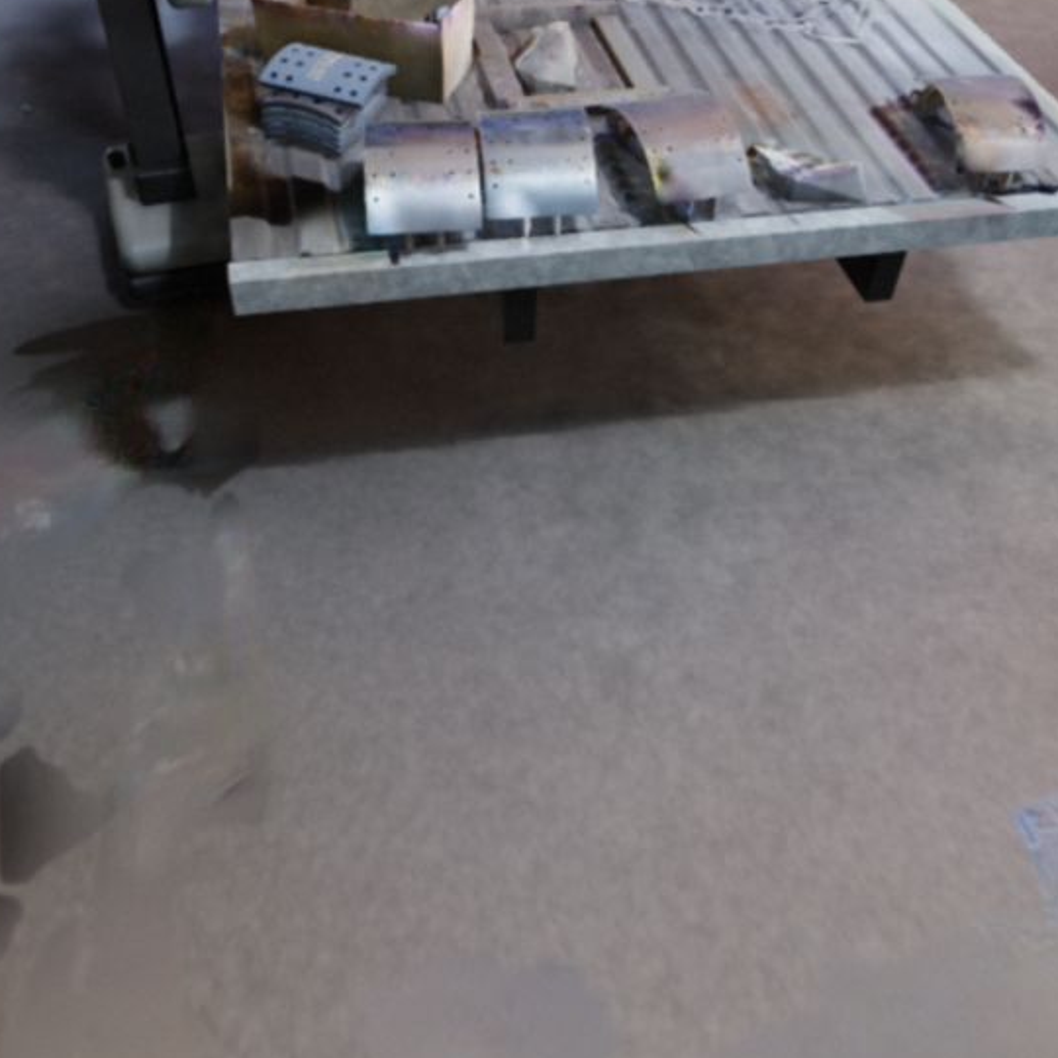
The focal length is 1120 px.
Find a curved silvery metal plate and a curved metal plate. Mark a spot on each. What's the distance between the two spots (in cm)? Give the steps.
Curved silvery metal plate: pixel (531, 187), depth ≈ 183.5 cm
Curved metal plate: pixel (680, 122), depth ≈ 193.0 cm
Offset in the image plane ≈ 28.4 cm
Depth offset = 193.0 - 183.5 = 9.5 cm
Straight-line distance = √(offset in the image plane² + depth offset²) = √(28.4² + 9.5²) = 29.9 cm
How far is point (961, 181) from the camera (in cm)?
211.7
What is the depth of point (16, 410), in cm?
238.3
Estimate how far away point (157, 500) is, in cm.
223.5
